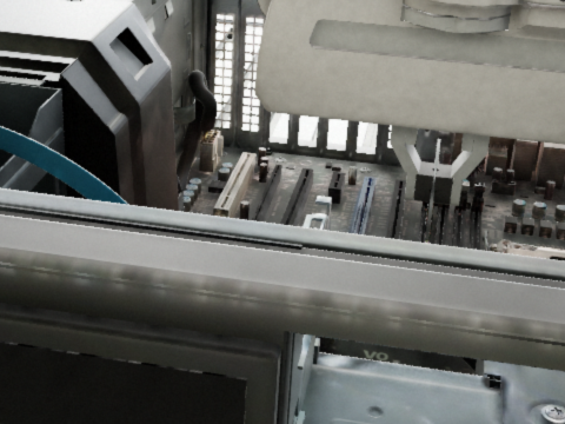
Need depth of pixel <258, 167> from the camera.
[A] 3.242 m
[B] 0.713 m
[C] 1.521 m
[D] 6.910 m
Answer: [B] 0.713 m
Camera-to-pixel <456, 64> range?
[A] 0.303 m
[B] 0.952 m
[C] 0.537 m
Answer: [C] 0.537 m
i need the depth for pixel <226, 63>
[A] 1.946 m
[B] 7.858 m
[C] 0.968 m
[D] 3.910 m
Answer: [C] 0.968 m
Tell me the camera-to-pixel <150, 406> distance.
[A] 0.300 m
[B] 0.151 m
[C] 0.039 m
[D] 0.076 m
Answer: [A] 0.300 m
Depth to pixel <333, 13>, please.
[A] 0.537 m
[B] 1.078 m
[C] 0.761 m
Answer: [A] 0.537 m
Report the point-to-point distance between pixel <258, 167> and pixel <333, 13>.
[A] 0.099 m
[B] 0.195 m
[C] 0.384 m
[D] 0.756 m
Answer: [B] 0.195 m
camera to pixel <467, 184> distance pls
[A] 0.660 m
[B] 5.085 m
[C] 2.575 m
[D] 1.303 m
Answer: [A] 0.660 m
